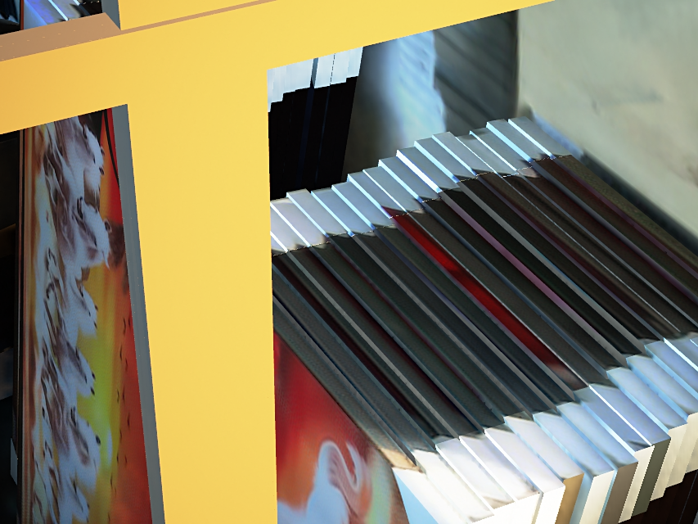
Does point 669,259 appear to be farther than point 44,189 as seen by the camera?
No

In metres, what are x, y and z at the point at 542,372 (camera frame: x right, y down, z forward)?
(0.138, 0.078, 1.110)

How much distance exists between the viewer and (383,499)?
105.0cm

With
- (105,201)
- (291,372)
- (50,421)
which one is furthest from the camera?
(50,421)

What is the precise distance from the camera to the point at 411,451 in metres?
1.04

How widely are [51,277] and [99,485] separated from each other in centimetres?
22.0

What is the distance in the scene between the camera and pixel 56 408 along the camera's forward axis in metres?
1.69

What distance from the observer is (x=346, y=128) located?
1.58m

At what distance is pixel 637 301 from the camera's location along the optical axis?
3.827 feet

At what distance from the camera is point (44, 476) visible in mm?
1774

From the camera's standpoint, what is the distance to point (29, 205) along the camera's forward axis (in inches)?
64.34

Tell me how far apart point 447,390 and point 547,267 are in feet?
0.53

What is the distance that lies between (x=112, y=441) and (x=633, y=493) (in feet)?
2.12

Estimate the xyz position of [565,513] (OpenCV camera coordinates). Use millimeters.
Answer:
(146, 170, 1050)

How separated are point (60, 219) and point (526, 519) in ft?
2.30

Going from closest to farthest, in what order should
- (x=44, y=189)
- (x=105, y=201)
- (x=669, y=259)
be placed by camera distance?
(x=669, y=259)
(x=105, y=201)
(x=44, y=189)

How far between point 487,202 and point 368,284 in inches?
5.44

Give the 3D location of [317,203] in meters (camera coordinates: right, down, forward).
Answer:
(-0.025, -0.047, 1.264)

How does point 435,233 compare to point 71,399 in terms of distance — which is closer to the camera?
point 435,233

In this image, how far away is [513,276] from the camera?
46.87 inches

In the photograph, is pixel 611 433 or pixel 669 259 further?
pixel 669 259

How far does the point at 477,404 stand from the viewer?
1084 mm

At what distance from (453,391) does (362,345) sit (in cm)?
8.1
